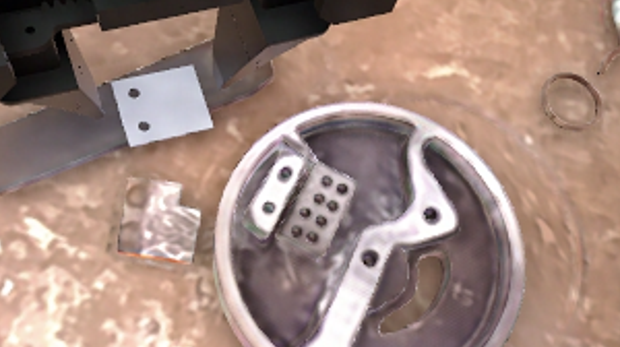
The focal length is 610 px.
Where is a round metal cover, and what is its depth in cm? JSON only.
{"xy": [306, 211], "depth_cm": 28.5}
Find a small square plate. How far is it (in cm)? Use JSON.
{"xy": [162, 93], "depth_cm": 30.5}
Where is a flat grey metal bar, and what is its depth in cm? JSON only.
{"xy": [48, 131], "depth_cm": 29.3}
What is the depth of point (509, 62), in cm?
35.1
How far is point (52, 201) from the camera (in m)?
0.288
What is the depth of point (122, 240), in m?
0.283
